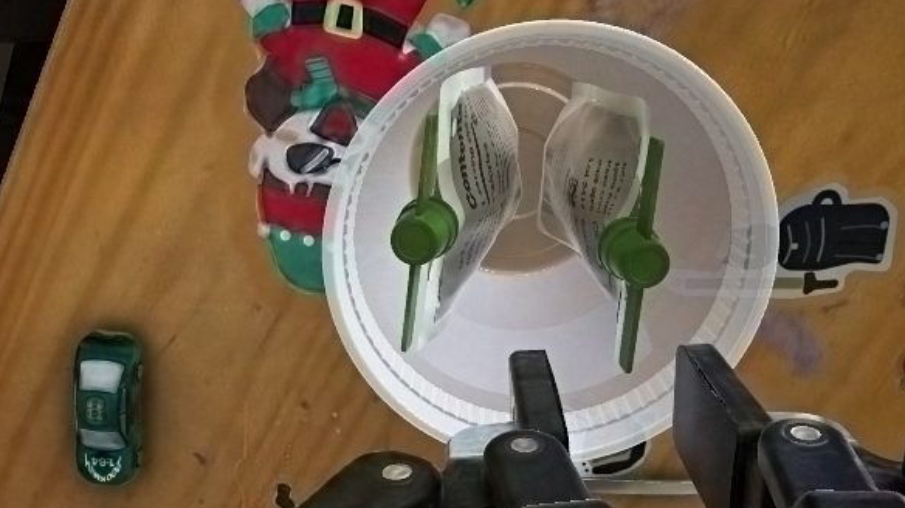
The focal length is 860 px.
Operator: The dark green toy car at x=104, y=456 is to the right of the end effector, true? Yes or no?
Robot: no
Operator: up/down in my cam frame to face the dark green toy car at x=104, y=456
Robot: Nudge it down.
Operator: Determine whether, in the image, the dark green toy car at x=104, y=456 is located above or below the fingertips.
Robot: The dark green toy car at x=104, y=456 appears below the fingertips in the image.
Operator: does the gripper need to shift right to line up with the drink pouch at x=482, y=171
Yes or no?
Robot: no
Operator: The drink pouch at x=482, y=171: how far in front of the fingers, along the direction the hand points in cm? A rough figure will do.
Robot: Roughly 12 cm ahead of the tips.
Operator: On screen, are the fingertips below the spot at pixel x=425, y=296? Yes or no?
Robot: Yes.
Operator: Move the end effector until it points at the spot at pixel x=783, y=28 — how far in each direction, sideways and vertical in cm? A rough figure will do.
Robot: Move 10 cm right and 6 cm up to align with the spot at pixel x=783, y=28.
